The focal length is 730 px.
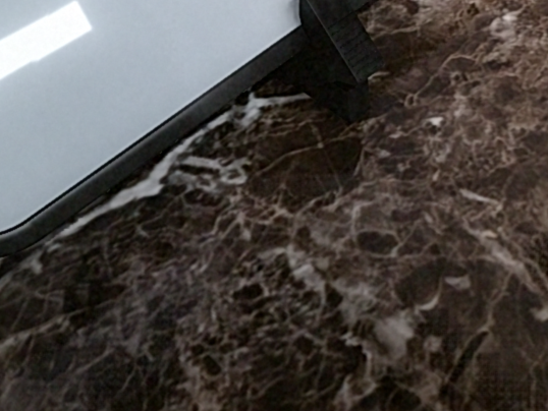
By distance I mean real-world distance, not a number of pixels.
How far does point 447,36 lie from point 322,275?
0.110 m

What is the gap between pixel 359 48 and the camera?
0.711ft

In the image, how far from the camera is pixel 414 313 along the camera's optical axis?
0.191 meters

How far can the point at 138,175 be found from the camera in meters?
0.221

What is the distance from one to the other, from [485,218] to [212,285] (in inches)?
3.17

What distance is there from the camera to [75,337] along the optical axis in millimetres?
188

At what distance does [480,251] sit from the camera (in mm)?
203

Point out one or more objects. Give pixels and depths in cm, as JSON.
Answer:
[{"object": "whiteboard stand", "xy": [315, 73], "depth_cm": 22.8}]

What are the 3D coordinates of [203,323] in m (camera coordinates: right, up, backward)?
(-0.018, -0.031, -0.190)

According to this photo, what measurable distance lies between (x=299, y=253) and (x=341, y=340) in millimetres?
29

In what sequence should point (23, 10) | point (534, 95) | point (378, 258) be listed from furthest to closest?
point (534, 95), point (378, 258), point (23, 10)

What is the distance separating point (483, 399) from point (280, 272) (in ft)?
0.202

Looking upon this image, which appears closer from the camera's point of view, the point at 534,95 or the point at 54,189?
the point at 54,189

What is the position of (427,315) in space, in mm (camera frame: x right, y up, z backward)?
(40, -29, -191)

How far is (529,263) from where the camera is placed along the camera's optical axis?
7.90 inches

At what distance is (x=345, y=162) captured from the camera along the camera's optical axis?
0.734 feet

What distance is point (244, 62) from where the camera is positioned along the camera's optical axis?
21.1 centimetres

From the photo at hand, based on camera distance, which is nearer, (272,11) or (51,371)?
(51,371)
